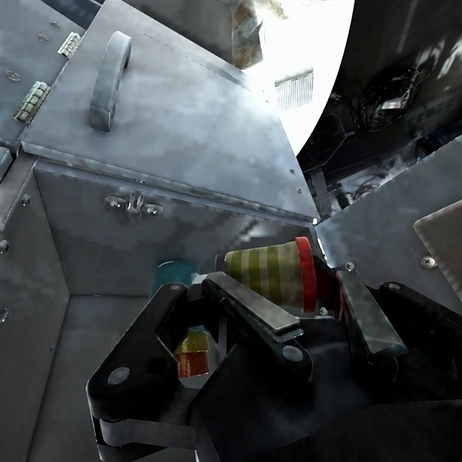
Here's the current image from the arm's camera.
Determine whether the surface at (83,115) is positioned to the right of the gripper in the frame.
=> no
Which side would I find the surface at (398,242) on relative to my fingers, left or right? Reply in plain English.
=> With respect to the fingers, the surface at (398,242) is located on the right.
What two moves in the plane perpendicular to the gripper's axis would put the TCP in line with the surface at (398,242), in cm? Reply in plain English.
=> In the gripper's own frame, pointing the fingers straight at the surface at (398,242) calls for a shift of 11.2 cm right and 1.2 cm up.
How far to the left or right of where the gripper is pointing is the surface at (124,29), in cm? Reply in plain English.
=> Lining my fingers up with the surface at (124,29) takes a sideways move of 13.9 cm left.
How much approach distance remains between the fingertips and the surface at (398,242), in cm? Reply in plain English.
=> The gripper's remaining advance to be level with the surface at (398,242) is 0.9 cm.
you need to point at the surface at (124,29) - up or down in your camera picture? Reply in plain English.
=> In my own camera frame, to point at the surface at (124,29) I have to go up.
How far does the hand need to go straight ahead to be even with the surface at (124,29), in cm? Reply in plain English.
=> Only counting the approach direction, the surface at (124,29) is forward of the fingertip plane by 15.3 cm.
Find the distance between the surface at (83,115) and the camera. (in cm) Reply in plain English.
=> Along the camera's viewing axis, the surface at (83,115) is 15.4 cm out.
